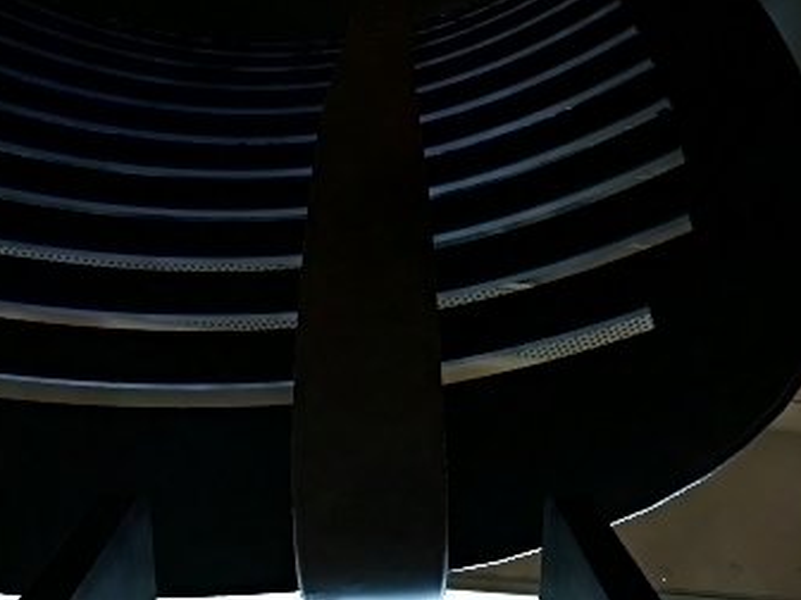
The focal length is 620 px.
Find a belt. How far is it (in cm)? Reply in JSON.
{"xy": [377, 482], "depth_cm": 14.8}
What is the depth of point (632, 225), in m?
0.19
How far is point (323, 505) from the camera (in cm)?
14.8
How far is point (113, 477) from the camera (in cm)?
18.2
